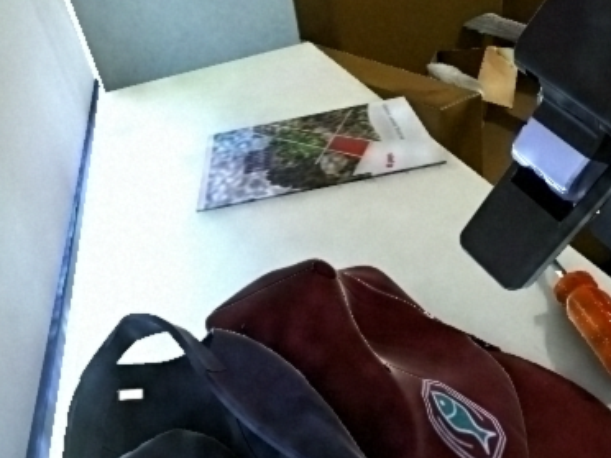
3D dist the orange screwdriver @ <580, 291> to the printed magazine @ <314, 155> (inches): 15
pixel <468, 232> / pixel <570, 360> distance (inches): 11
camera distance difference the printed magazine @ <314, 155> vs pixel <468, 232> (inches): 22
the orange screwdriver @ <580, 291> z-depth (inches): 15
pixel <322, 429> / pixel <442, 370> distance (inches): 5
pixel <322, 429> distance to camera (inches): 8
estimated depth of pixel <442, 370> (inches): 13
